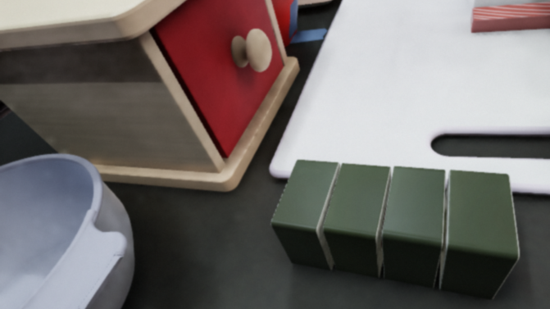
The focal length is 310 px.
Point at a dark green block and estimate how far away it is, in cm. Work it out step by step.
Pixel: (473, 270)
Endpoints: (477, 297), (486, 172)
Apparent size = √((486 - 477)² + (297 - 172)²) = 125 px
Physical size ≈ 5.0 cm
Distance from the camera = focal length · physical size / apparent size = 310 · 5.0 / 125 = 12.4 cm
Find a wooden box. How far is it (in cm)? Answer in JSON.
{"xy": [214, 72], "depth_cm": 18.1}
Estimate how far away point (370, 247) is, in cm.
12.2
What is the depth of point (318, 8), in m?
0.373
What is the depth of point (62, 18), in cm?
12.6
